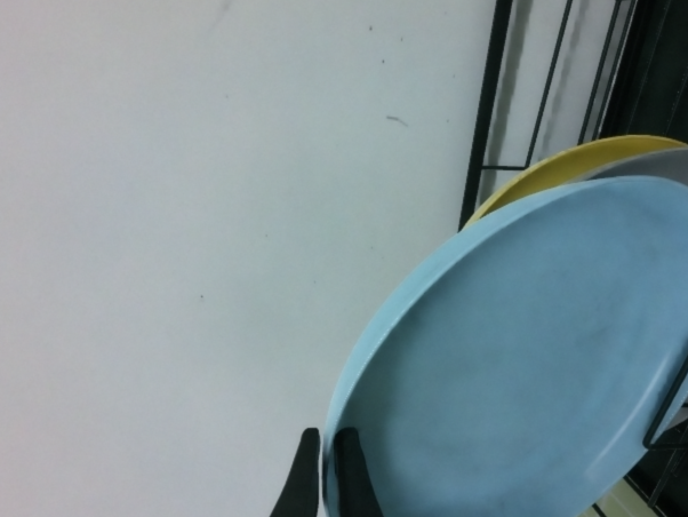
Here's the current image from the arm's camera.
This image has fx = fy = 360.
Depth of the spot at (585, 66) from the viewer, in millimeters? Format: JSON
Answer: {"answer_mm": 331}
Depth reading at the spot at (127, 379), in millimeters? Format: JSON
Answer: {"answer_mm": 361}
Is the spot at (423, 58) or the spot at (617, 380) the nearer one? Format: JSON
Answer: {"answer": "spot at (617, 380)"}
Order the spot at (58, 37) and the spot at (8, 284) by distance to the camera: which is closest? Format: JSON
Answer: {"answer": "spot at (58, 37)"}
What distance separates the spot at (58, 37) from the spot at (681, 294), in millimeters? Format: JSON
Answer: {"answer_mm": 401}
